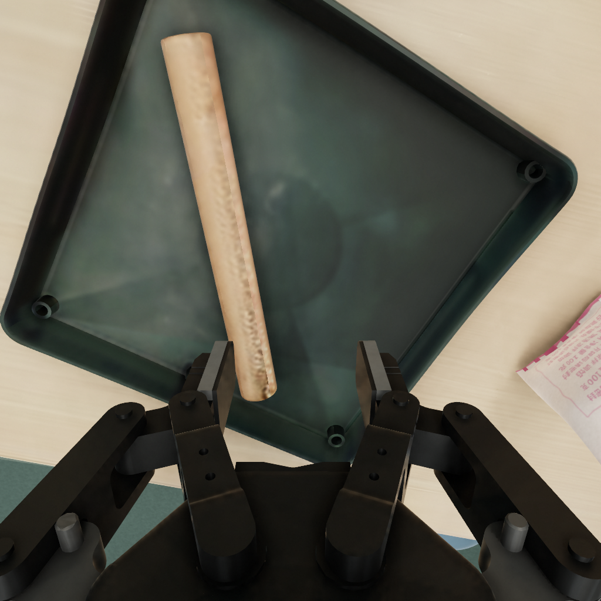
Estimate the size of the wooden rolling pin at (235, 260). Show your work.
Real span ≈ 23.7 cm
Opposite edges: (184, 33), (266, 398)
Apparent span = √((266 − 184)² + (398 − 33)²) = 374 px
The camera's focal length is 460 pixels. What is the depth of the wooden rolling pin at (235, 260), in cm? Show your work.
Distance = focal length × real span / apparent span = 460 × 23.7 / 374 = 29.1 cm
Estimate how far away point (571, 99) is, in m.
0.286
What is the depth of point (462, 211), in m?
0.310
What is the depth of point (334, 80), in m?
0.278
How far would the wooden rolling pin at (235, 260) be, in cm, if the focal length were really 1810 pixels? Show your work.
Distance = focal length × real span / apparent span = 1810 × 23.7 / 374 = 114.7 cm
